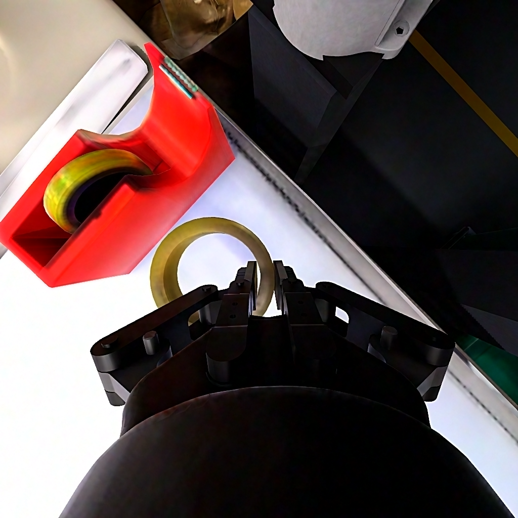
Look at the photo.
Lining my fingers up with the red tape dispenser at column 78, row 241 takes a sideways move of 14.7 cm to the left.
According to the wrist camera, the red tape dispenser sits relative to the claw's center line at 2.4 cm up.
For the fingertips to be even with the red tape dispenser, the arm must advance 1.1 cm.
